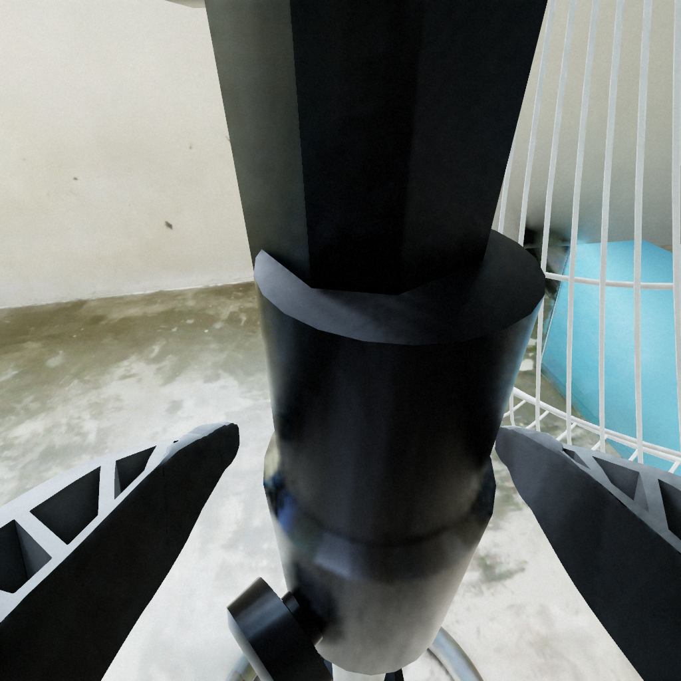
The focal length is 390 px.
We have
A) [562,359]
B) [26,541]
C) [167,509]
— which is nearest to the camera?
[26,541]

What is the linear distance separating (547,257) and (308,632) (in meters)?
1.724

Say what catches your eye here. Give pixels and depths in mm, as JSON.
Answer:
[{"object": "fan stand", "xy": [414, 271], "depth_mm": 50}]

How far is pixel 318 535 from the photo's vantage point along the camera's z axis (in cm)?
7.2

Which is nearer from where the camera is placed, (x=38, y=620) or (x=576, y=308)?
(x=38, y=620)

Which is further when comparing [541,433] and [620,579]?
[541,433]

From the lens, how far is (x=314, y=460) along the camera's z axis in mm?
61

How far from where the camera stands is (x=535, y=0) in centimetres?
3.8

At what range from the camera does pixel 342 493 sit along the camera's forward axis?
0.203 feet

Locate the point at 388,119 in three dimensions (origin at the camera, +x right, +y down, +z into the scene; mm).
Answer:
(5, -21, 37)

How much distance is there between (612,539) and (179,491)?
3.39 inches

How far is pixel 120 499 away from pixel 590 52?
0.126m

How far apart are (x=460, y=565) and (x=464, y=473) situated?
0.089 ft

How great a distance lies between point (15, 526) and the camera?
0.209 feet

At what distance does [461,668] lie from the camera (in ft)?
1.952

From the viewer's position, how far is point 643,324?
1217mm

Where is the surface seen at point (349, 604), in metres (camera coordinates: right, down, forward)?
(0.002, 0.052, 0.077)

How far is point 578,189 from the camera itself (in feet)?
0.301
